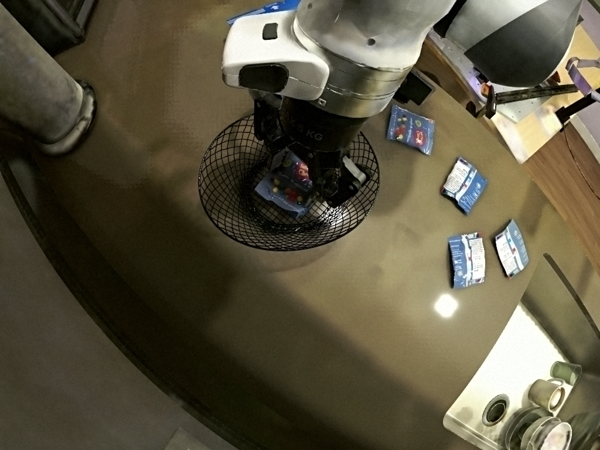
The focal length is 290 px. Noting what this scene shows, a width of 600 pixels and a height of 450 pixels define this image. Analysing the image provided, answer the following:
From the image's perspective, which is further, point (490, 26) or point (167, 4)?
point (167, 4)

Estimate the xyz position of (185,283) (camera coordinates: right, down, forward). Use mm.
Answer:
(-164, 84, 392)

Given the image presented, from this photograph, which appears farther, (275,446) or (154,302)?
(154,302)

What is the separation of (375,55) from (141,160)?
0.402 metres

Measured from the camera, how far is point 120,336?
28.6 cm

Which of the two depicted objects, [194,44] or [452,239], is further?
[194,44]

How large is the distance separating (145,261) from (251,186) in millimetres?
196

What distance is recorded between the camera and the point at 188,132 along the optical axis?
424 mm

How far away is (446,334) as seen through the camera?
1.314 feet

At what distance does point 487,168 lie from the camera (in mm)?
444

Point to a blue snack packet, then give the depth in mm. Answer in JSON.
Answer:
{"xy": [416, 126], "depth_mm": 434}

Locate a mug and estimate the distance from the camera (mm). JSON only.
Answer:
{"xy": [543, 395], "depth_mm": 533}

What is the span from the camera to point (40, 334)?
0.601 feet

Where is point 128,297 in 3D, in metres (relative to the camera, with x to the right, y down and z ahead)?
(-0.246, 0.104, 0.362)

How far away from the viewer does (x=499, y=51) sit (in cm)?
14.1

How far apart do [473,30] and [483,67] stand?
3.3 centimetres

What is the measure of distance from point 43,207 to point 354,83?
0.478 metres

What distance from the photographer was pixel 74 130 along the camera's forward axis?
40.1cm

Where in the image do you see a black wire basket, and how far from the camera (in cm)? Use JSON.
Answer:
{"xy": [277, 225], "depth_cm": 40.8}

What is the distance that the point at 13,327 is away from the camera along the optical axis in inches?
6.15
